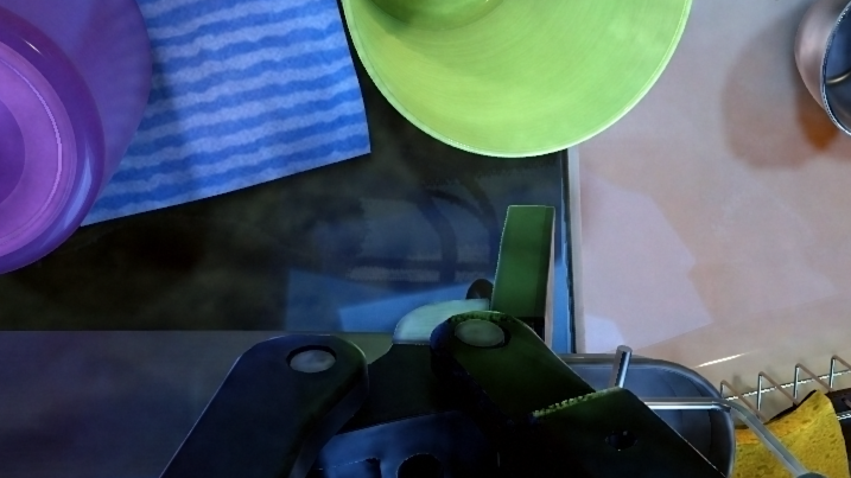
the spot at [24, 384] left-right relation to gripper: Left.
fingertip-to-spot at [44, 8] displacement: Left: 13 cm, up: 3 cm, forward: 5 cm.
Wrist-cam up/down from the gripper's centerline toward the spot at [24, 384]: Down.
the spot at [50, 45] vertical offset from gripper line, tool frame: Up: 2 cm.
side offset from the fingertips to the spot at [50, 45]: Left: 13 cm.
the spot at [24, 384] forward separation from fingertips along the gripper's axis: 3 cm.
